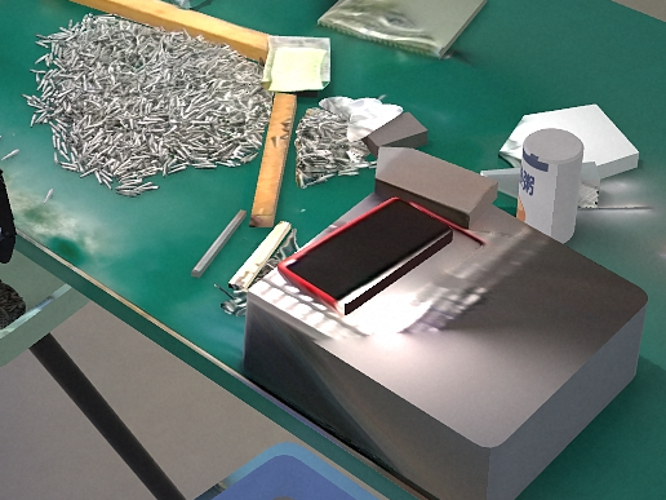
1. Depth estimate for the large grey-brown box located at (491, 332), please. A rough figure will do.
approx. 1.4m
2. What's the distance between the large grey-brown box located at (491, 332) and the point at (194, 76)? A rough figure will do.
approx. 0.7m
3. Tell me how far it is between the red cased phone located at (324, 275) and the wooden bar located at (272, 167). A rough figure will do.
approx. 0.3m
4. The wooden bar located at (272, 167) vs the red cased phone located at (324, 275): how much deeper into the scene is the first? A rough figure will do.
approx. 0.3m
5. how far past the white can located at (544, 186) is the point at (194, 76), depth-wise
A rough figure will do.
approx. 0.3m
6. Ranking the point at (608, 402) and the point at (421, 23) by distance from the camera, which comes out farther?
the point at (421, 23)
